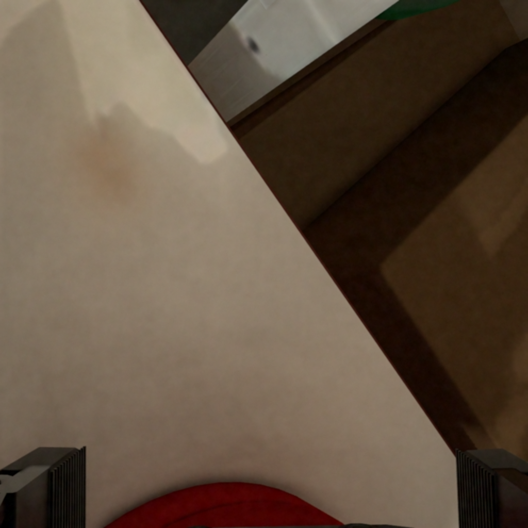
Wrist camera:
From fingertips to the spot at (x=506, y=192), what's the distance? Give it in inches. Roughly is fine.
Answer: 10 inches
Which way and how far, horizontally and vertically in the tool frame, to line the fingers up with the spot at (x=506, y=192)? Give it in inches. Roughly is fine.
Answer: 5 inches right / 4 inches up
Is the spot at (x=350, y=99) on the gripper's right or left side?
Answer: Right
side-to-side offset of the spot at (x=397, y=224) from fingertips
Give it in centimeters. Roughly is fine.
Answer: 7 centimeters right
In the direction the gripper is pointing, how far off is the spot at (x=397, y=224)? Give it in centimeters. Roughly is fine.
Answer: 20 centimeters
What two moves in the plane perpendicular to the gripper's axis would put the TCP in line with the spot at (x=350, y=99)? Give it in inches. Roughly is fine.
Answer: 3 inches right / 8 inches up
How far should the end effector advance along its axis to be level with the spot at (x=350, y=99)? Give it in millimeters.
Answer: 335 millimeters
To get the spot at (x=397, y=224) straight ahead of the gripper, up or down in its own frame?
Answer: Up
